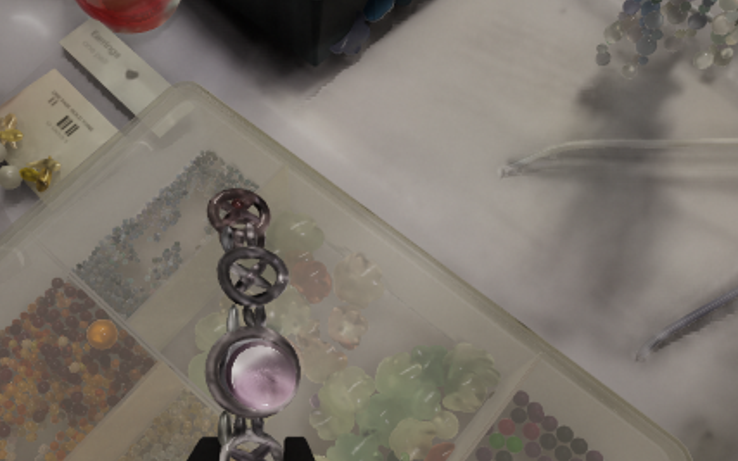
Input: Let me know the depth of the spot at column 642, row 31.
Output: Around 22.8 cm.
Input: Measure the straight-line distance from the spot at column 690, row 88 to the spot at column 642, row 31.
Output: Around 4.5 cm.
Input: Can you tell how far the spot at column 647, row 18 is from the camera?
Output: Around 22.2 cm.
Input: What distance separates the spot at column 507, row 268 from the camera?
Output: Around 22.4 cm.
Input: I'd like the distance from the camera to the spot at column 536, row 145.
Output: Around 24.5 cm.
